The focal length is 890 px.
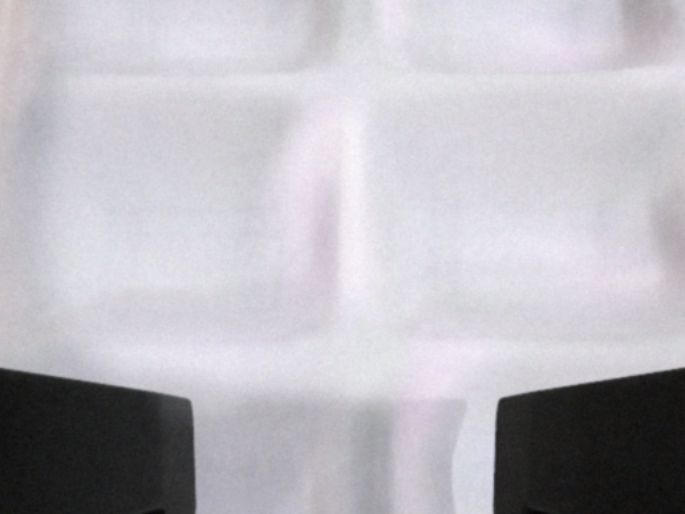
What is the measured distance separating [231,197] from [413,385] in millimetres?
39

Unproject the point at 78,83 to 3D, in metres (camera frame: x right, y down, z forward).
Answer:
(-0.033, -0.022, 0.112)

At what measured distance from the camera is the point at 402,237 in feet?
0.38

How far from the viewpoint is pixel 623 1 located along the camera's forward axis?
0.422 ft

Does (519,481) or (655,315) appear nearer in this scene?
(519,481)

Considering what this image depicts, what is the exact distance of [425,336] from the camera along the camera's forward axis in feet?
0.33

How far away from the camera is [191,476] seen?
9.2 cm

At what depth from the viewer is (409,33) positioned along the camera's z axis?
0.13m

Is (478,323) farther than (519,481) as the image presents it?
Yes

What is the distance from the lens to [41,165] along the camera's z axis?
11.4 cm

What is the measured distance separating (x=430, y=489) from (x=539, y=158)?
4.6 centimetres

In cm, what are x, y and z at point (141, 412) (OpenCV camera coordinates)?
(-1.6, 1.2, 7.1)

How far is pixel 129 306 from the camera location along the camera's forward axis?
0.391 ft

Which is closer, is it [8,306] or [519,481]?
[519,481]

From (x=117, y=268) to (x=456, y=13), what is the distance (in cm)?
6.4

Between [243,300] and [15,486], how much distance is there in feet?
0.24

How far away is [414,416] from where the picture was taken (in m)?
0.10

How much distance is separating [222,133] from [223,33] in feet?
0.09

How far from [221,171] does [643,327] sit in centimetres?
5.8

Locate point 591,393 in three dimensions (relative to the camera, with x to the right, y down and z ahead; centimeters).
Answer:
(1.7, 0.9, 6.0)

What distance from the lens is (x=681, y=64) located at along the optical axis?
0.373ft
